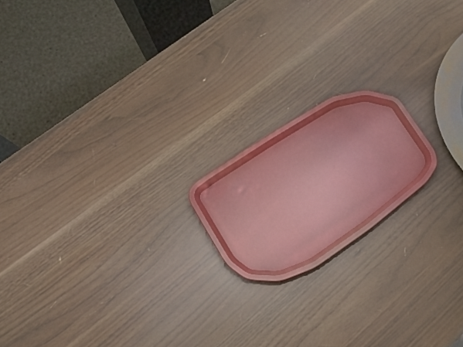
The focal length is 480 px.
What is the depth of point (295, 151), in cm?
53.3
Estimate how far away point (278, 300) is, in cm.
48.8
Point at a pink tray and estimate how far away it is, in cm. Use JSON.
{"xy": [274, 205], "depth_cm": 51.5}
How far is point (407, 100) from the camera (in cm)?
55.2
